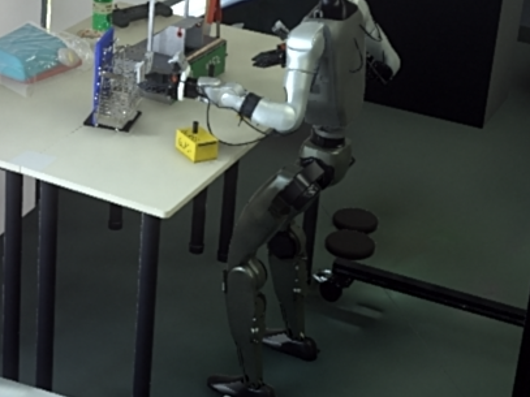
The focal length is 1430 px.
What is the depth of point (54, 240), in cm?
344.7
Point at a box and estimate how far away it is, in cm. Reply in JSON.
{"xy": [194, 141], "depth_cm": 343.7}
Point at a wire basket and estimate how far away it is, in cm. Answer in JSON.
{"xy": [123, 111], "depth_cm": 360.9}
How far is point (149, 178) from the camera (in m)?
3.349
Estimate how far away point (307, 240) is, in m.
4.409
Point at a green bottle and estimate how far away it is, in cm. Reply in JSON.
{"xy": [102, 17], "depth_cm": 422.3}
